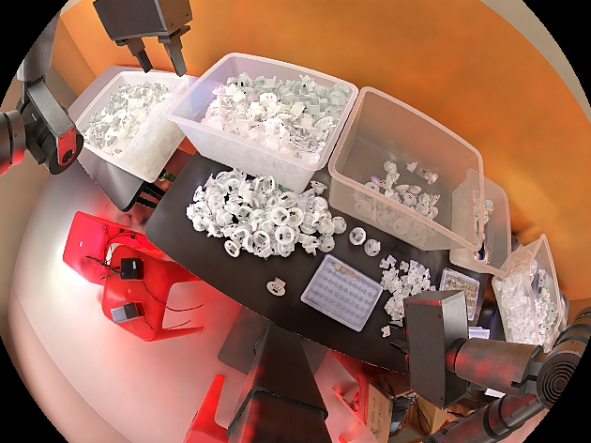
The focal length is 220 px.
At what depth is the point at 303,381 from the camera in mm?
412

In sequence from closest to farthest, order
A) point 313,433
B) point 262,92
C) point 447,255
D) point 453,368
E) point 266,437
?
point 453,368 < point 266,437 < point 313,433 < point 262,92 < point 447,255

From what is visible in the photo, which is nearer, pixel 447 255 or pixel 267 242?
pixel 267 242

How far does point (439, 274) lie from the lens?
39.9cm

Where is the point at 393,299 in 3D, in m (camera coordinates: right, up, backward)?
(0.190, -0.152, -0.375)

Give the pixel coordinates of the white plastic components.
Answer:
(406, 202)

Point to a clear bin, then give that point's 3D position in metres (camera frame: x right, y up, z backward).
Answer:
(366, 146), at (0.166, 0.175, -0.473)

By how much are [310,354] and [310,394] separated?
0.669 meters

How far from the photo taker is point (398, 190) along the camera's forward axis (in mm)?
423

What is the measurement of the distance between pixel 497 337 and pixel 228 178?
0.797 m

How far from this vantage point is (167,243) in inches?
15.04

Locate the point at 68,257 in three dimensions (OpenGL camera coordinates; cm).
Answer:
(-102.3, -16.2, -58.7)

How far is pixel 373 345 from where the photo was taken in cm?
35.2

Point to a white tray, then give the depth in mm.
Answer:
[325, 295], 369 mm

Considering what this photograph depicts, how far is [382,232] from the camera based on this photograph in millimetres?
418

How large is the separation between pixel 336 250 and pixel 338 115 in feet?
0.787

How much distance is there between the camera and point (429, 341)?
20.0 cm

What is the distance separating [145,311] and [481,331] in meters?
0.971

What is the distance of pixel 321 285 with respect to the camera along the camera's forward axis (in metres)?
0.379

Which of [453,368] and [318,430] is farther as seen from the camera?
[318,430]
